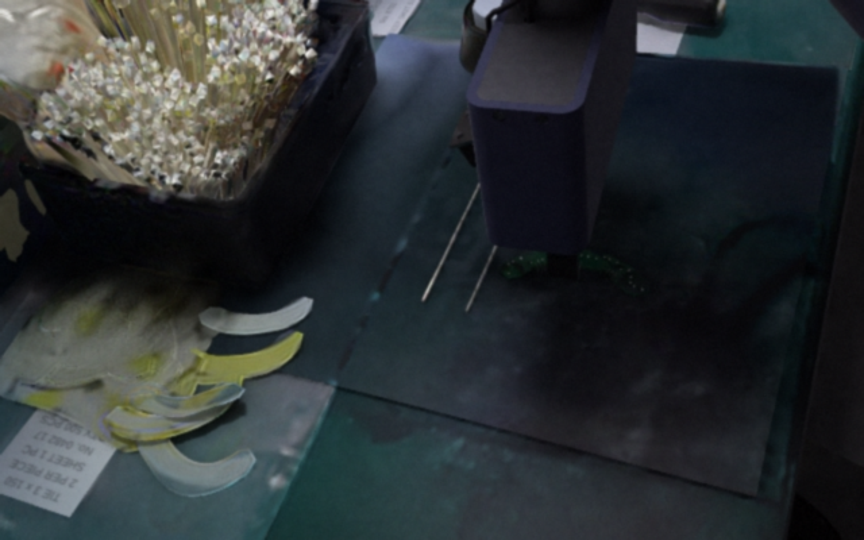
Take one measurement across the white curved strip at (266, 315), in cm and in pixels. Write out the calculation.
Actual size ≈ 6.2 cm
Opposite edges: (203, 324), (311, 310)
Size in pixels = √((311 − 203)² + (324 − 310)²) = 109 px
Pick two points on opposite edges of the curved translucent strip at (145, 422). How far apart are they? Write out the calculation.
Actual size ≈ 5.6 cm
Opposite edges: (108, 425), (213, 419)
Size in pixels = √((213 − 108)² + (425 − 419)²) = 105 px
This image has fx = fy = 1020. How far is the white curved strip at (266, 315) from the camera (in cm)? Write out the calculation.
Distance from the camera = focal length × actual size ÷ size in pixels = 1020 × 6.2 ÷ 109 = 58.0 cm
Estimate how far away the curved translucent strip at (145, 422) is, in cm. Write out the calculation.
Distance from the camera = focal length × actual size ÷ size in pixels = 1020 × 5.6 ÷ 105 = 54.4 cm
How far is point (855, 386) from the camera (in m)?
1.047
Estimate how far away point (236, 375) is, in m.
0.545
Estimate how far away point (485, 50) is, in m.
0.417
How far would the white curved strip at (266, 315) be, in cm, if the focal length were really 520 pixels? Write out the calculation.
Distance from the camera = focal length × actual size ÷ size in pixels = 520 × 6.2 ÷ 109 = 29.6 cm
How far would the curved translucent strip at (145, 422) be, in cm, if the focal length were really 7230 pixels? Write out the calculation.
Distance from the camera = focal length × actual size ÷ size in pixels = 7230 × 5.6 ÷ 105 = 385.6 cm
